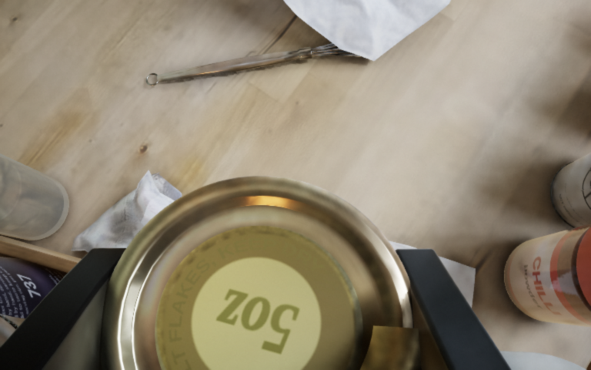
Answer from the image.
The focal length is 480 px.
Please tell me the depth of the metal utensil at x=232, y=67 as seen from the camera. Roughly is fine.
35 centimeters.
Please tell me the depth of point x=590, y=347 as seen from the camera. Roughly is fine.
30 centimeters.
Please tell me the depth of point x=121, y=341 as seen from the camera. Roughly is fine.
7 centimeters.
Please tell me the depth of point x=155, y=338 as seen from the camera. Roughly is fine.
7 centimeters.
